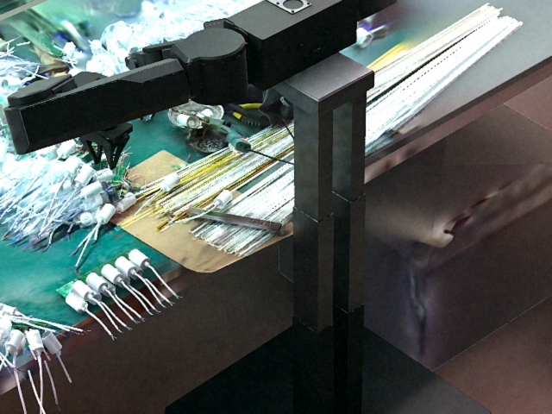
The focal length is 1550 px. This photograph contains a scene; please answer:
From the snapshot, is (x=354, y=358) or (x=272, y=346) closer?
(x=354, y=358)

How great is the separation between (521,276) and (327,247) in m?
1.100

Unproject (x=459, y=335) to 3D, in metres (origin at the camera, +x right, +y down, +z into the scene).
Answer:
(0.485, 0.342, 4.118)

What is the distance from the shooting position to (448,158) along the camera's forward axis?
13.925 feet

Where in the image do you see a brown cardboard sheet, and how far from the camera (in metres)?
[166, 241], 3.348 metres

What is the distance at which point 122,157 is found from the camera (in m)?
3.479

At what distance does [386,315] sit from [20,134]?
154.7cm

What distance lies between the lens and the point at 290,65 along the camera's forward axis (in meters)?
3.029

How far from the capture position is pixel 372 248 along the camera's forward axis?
158.10 inches

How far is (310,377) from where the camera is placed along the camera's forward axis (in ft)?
11.363

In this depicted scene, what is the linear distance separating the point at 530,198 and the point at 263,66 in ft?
4.396

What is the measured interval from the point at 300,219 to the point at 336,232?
0.406ft

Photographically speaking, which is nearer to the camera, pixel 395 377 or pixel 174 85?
pixel 174 85

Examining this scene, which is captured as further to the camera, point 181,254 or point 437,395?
point 437,395

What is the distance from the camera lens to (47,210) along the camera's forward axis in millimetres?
3392

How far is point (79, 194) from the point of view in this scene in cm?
336.4

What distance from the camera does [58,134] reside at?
2.819 metres

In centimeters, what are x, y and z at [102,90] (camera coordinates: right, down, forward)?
(-31.7, -21.3, 284.0)
